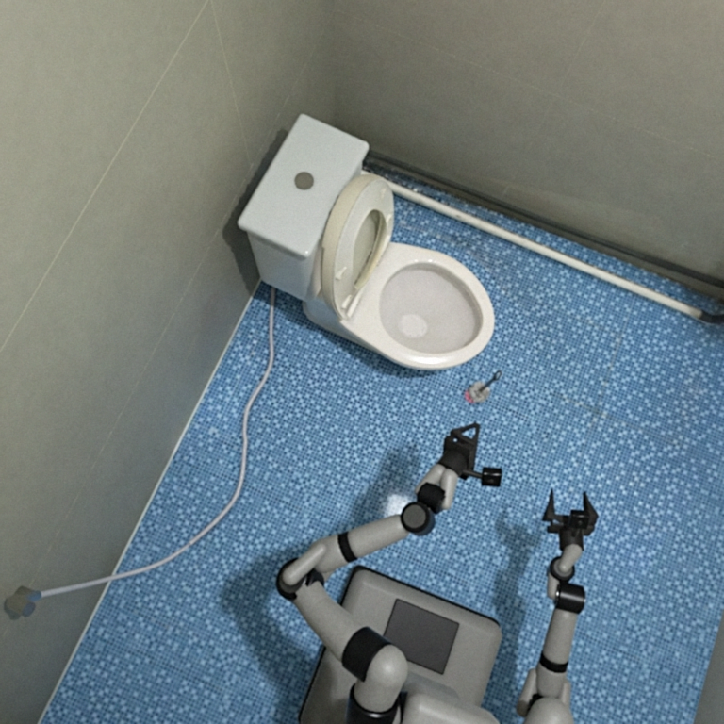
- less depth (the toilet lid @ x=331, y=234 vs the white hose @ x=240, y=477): The toilet lid.
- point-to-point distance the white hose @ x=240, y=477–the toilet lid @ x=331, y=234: 3.2 feet.
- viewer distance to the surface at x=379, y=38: 6.4 feet.
